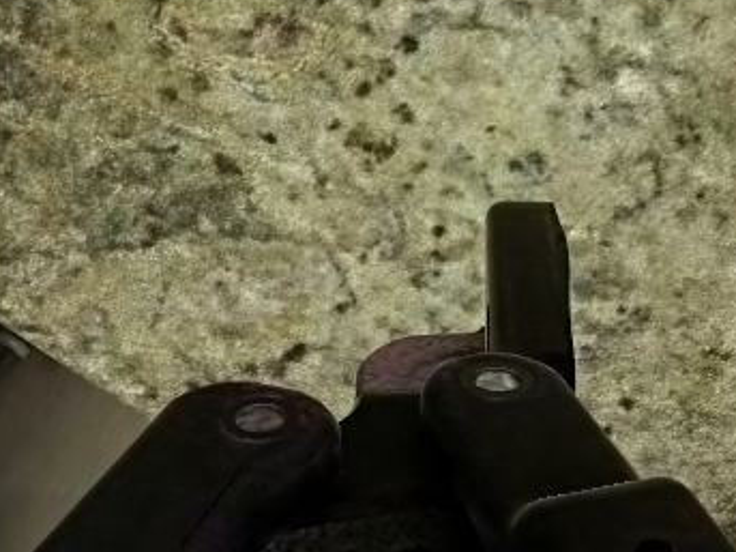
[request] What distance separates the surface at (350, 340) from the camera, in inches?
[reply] roughly 18.4 inches
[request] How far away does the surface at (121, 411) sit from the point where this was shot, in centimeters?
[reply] roughly 111.7 centimeters
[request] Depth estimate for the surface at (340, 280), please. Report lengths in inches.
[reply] roughly 17.8 inches
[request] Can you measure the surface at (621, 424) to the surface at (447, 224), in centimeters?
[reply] roughly 9.2 centimeters
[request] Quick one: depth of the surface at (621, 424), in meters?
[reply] roughly 0.479 meters
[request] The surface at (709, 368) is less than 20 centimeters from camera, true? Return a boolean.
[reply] false
